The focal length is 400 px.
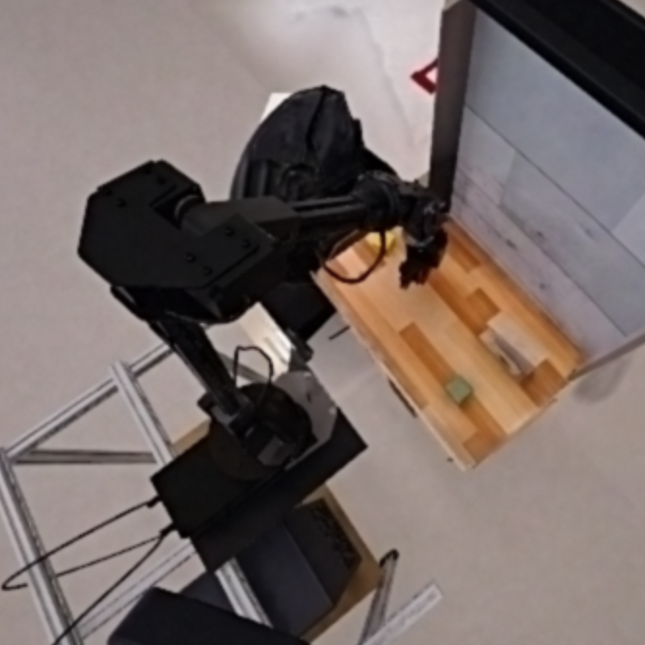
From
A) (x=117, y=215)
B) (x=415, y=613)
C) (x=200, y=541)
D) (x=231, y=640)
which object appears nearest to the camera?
(x=231, y=640)

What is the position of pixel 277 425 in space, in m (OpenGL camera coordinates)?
(-0.049, -0.120, -0.478)

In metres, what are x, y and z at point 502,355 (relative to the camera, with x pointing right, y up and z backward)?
(0.258, -0.047, -0.534)

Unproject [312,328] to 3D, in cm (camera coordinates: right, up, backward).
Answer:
(-2.2, -1.8, -119.8)

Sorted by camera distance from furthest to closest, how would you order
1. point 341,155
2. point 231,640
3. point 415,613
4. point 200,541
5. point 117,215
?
1. point 341,155
2. point 200,541
3. point 415,613
4. point 117,215
5. point 231,640

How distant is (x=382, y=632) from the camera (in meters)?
0.479

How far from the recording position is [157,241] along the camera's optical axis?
0.219m

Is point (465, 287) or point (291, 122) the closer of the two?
point (465, 287)

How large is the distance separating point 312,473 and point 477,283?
38.0 centimetres

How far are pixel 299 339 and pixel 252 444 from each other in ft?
0.791

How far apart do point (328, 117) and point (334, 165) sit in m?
0.119

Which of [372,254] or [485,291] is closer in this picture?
[485,291]

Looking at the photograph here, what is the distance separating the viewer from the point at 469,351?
0.581m

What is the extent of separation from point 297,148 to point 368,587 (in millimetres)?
898

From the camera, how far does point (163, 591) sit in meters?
0.196

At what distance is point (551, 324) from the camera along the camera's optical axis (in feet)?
1.852

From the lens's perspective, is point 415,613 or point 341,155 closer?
point 415,613

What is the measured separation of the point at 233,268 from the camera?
0.692 ft

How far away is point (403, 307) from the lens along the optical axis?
2.066ft

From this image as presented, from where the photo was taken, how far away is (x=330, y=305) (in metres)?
1.178

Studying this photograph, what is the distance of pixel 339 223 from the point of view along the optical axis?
333 millimetres

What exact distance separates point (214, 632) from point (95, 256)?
17.9 cm

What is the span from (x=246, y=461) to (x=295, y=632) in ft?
1.013
